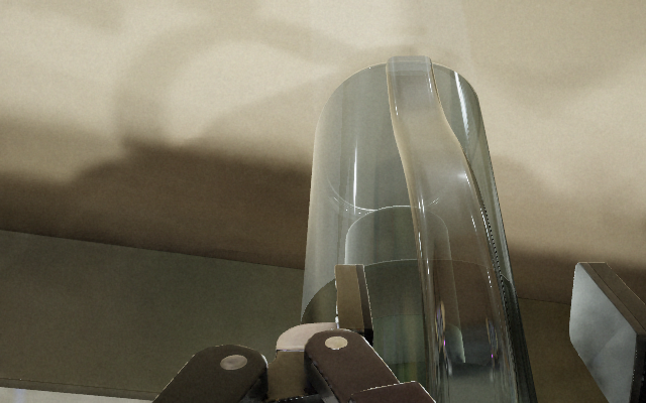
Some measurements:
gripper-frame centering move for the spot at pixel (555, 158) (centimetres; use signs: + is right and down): (9.7, 2.4)
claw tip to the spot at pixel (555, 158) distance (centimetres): 25.7
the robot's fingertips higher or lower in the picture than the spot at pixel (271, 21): lower
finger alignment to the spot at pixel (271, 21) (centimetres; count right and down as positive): (-6.6, -5.8)
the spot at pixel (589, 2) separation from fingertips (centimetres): 20.3
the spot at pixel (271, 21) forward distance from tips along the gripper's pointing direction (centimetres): 17.7
